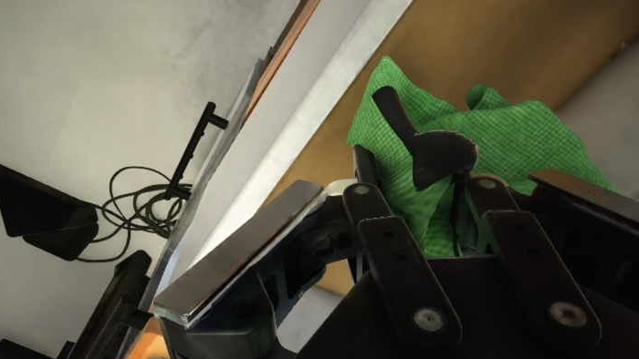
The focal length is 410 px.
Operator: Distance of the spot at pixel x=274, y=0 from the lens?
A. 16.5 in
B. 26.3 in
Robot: B
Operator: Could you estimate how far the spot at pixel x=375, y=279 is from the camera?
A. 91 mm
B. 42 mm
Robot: A
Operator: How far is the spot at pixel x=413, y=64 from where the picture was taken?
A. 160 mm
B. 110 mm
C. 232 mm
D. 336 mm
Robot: C
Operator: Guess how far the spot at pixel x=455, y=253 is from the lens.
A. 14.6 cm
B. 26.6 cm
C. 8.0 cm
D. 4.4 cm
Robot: A
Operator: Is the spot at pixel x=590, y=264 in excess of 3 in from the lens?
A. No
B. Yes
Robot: B
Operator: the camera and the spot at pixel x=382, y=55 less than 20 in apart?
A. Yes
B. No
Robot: A
